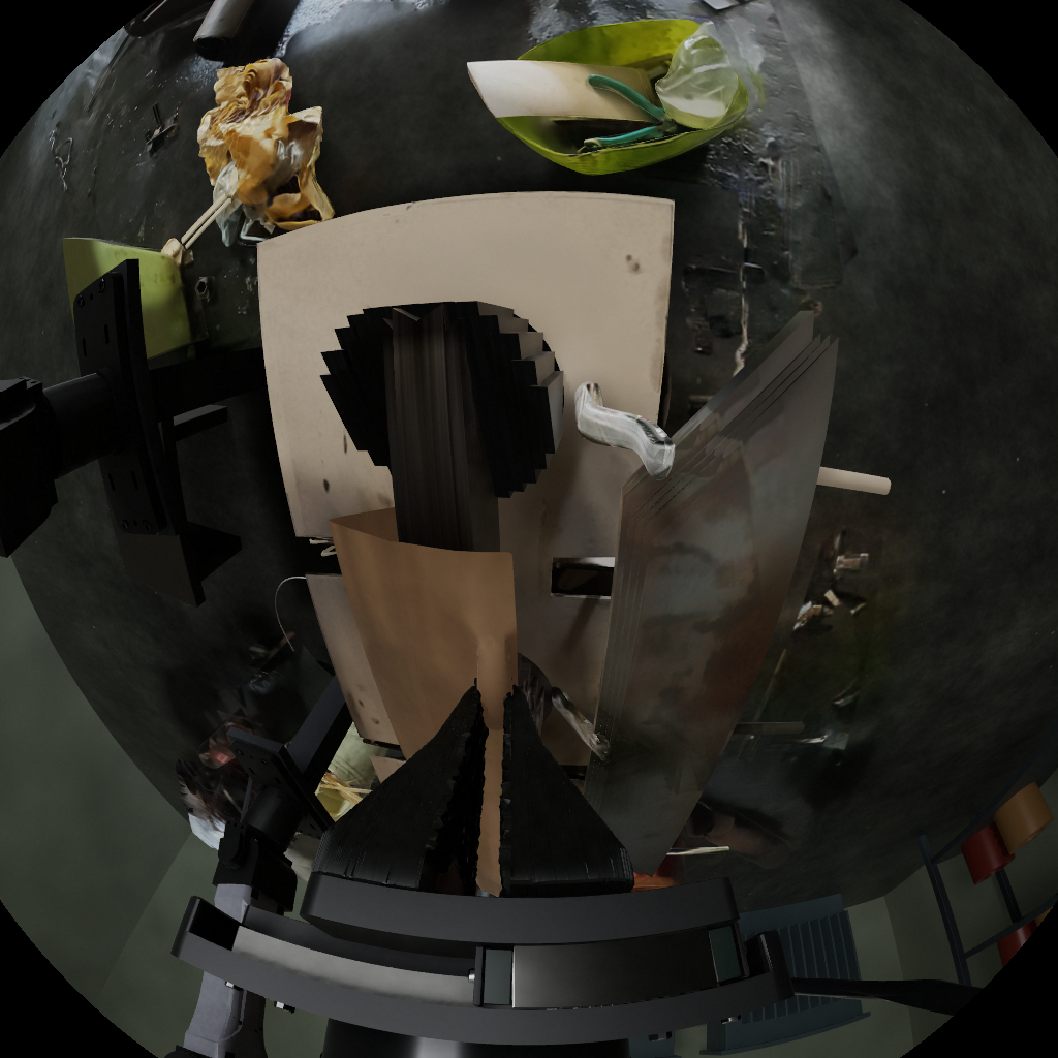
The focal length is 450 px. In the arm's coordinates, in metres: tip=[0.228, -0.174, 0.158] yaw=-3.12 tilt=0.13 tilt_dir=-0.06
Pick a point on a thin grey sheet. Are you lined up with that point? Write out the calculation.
Thin grey sheet: pixel (676, 702)
Going straight down, the gripper lands at: (538, 536)
Error right in the image ~ 0.081 m
Error up in the image ~ -0.074 m
Image right, in the arm's axes = (cos(yaw), sin(yaw)) = (cos(-3.12), sin(-3.12)) = (-1.000, -0.022)
Image up, in the arm's axes = (-sin(yaw), cos(yaw)) = (0.022, -1.000)
Move = error right * image right + error up * image up = 0.081 * (-1.000, -0.022) + (-0.074) * (0.022, -1.000) = (-0.083, 0.072) m
Target = tip + move = (0.228, -0.174) + (-0.083, 0.072) = (0.145, -0.102) m
Length of the move = sqrt((-0.083)**2 + 0.072**2) = 0.110 m
Lined up (within 0.02 m)? 0.110 >= 0.02, so no
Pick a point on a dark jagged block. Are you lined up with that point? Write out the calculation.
Dark jagged block: pixel (523, 414)
Going straight down, the gripper lands at: (538, 536)
Error right in the image ~ 0.000 m
Error up in the image ~ 0.074 m
Image right, in the arm's axes = (cos(yaw), sin(yaw)) = (cos(-3.12), sin(-3.12)) = (-1.000, -0.022)
Image up, in the arm's axes = (-sin(yaw), cos(yaw)) = (0.022, -1.000)
Move = error right * image right + error up * image up = 0.000 * (-1.000, -0.022) + 0.074 * (0.022, -1.000) = (0.002, -0.074) m
Target = tip + move = (0.228, -0.174) + (0.002, -0.074) = (0.230, -0.248) m
Length of the move = sqrt(0.002**2 + (-0.074)**2) = 0.074 m
Lined up (within 0.02 m)? 0.074 >= 0.02, so no
